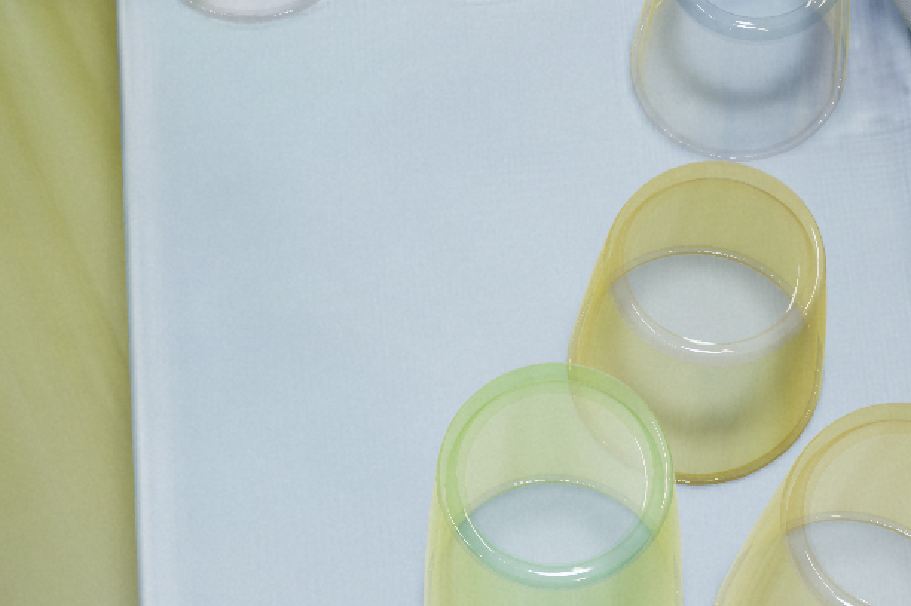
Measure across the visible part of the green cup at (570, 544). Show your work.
Actual size ~ 6.8 cm
Endpoints: (426, 544), (682, 544)
Apparent size = 682 - 426 = 256 px
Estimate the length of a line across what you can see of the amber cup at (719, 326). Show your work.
Actual size ~ 7.7 cm
Endpoints: (588, 283), (824, 361)
Apparent size = sqrt((824 - 588)**2 + (361 - 283)**2) = 249 px
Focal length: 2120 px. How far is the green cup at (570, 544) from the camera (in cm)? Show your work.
Distance = focal length * actual size / apparent size = 2120 * 6.8 / 256 = 56.3 cm
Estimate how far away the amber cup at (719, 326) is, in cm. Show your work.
Distance = focal length * actual size / apparent size = 2120 * 7.7 / 249 = 65.6 cm
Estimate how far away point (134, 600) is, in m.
0.687
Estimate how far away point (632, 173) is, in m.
0.710
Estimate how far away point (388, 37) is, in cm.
73.3
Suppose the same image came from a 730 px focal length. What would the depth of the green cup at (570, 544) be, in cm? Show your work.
Distance = focal length * actual size / apparent size = 730 * 6.8 / 256 = 19.4 cm
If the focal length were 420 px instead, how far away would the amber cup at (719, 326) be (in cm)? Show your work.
Distance = focal length * actual size / apparent size = 420 * 7.7 / 249 = 13.0 cm
